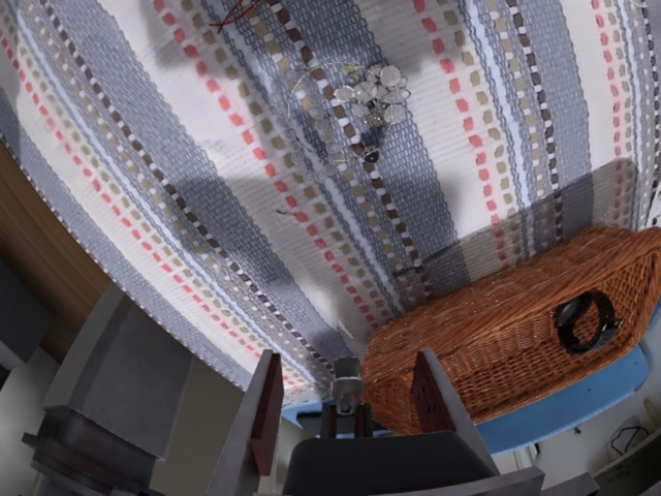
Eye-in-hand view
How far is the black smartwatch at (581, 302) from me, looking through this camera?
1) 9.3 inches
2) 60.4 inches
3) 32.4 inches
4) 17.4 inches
1
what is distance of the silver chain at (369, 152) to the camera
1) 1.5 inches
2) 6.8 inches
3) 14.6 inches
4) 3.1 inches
2
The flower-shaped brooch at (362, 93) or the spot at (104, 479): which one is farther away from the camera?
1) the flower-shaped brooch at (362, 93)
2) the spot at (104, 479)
2
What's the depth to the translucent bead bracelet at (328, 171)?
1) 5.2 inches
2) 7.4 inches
2
